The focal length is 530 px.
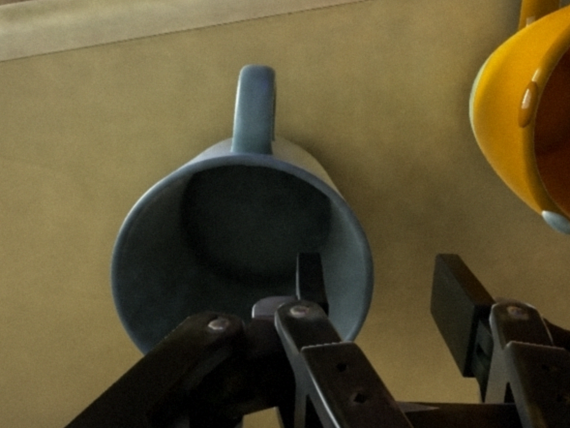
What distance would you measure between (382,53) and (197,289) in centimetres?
13.8

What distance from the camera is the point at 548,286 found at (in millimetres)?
278

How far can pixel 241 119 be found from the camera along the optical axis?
0.17m

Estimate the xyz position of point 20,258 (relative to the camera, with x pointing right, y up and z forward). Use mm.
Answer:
(-131, -22, 273)

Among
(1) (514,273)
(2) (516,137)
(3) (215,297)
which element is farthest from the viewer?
(1) (514,273)

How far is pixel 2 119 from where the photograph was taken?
0.25 meters

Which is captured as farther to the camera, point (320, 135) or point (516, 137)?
point (320, 135)

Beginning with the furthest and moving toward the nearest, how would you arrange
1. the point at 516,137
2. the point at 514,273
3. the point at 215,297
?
1. the point at 514,273
2. the point at 215,297
3. the point at 516,137

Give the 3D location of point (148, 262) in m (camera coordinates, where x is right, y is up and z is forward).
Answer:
(-0.052, -0.019, 0.207)

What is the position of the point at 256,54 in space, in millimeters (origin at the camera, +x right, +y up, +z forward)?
(-13, 74, 244)

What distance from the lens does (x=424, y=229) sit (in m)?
0.27

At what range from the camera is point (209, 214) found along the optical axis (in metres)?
0.26

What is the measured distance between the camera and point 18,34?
0.24 metres

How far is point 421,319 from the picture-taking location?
0.28m

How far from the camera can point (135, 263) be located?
19.4cm

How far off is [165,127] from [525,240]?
7.58 inches

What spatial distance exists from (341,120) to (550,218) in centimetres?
11.3

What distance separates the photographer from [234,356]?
11.4 cm

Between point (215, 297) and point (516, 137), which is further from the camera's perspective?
point (215, 297)

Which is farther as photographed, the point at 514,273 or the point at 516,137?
the point at 514,273

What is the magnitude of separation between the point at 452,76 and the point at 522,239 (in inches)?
3.71

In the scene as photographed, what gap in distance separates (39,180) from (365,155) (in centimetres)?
15.8

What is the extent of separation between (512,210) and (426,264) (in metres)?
0.05
